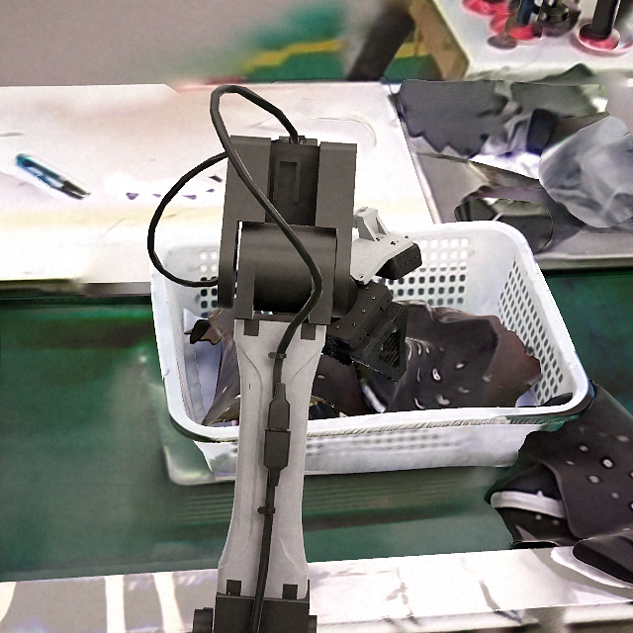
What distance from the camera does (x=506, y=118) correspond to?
202.7 cm

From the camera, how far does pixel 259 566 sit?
44.11 inches

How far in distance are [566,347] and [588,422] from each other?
3.08 inches

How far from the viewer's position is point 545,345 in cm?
157.7

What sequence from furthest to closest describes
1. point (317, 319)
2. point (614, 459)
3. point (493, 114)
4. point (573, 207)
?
1. point (493, 114)
2. point (573, 207)
3. point (614, 459)
4. point (317, 319)

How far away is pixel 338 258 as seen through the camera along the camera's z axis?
110.5 centimetres

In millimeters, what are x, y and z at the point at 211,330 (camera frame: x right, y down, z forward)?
(-106, 14, 1626)

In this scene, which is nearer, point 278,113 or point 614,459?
point 278,113

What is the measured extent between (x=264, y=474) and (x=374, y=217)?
45.1cm

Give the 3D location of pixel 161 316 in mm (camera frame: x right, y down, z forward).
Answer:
(-148, 0, 1544)

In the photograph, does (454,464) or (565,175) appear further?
(565,175)

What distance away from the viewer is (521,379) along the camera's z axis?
1576 mm

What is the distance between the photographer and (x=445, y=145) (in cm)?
196.3

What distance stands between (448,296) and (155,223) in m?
0.45

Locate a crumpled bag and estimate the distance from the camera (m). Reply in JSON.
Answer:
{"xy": [577, 164], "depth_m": 1.868}

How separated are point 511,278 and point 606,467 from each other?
0.25 meters

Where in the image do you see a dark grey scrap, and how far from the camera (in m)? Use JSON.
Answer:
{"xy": [481, 120], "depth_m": 2.013}

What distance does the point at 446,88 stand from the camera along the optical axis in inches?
80.26

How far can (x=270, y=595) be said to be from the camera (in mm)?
1129
